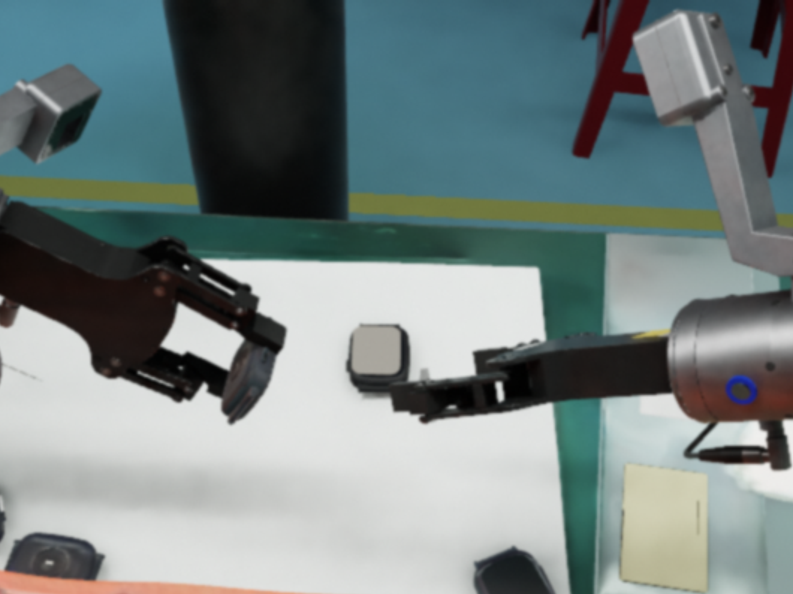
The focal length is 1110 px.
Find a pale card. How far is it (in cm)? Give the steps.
Location: (659, 543)
Edges: (621, 526), (707, 530)
Apparent span = √((707 - 621)² + (530 - 526)²) = 86 px
Physical span ≈ 5.4 cm
Distance from the camera = focal length × physical span / apparent span = 1110 × 5.4 / 86 = 69.7 cm
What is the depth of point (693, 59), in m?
0.46
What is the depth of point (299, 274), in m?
0.82
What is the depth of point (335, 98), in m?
0.83
